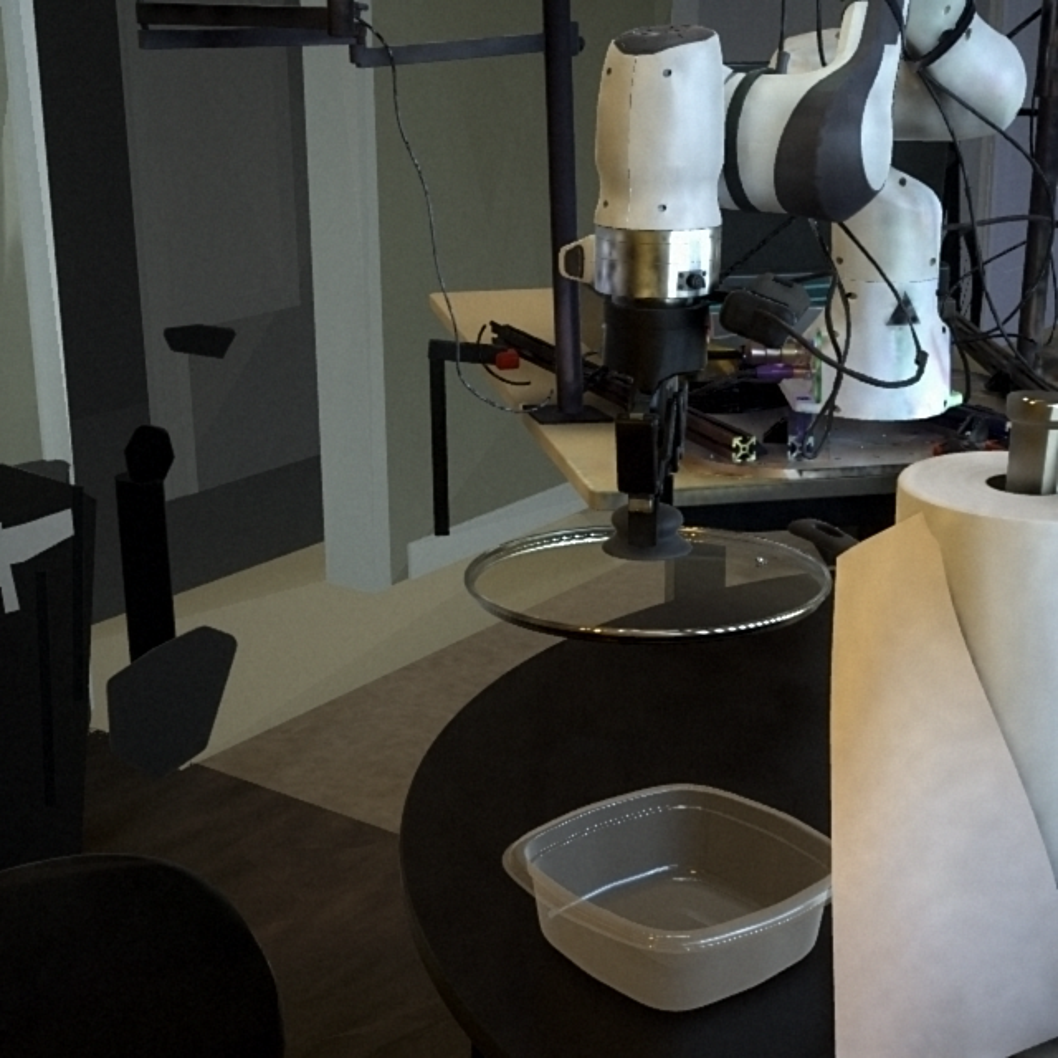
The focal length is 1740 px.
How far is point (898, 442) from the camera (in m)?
1.823
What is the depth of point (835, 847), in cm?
85.3
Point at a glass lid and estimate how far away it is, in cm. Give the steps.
Pixel: (624, 599)
Edges: (464, 573), (829, 573)
Span in the image = 829 - 464 = 365 px
Real span ≈ 26.8 cm
Depth = focal length × real span / span in the image = 1740 × 26.8 / 365 = 127.8 cm
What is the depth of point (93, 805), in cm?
286.9
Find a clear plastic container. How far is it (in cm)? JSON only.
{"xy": [701, 938], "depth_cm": 90.7}
